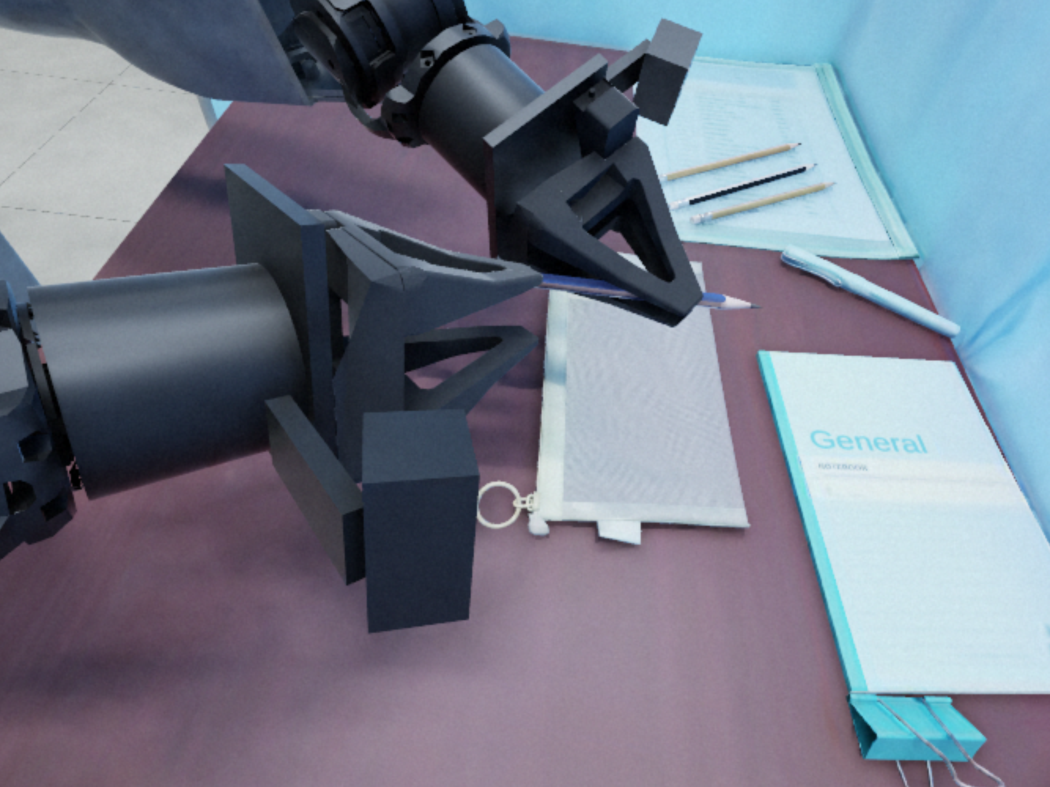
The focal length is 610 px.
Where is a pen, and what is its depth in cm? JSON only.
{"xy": [909, 310], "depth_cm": 45.5}
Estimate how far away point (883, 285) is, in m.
0.48
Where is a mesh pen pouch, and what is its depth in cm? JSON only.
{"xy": [647, 455], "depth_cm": 35.3}
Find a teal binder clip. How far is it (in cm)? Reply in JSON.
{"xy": [907, 726], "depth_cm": 26.8}
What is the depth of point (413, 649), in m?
0.28
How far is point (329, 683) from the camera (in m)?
0.27
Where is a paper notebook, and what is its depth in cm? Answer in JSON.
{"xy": [954, 554], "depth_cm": 33.7}
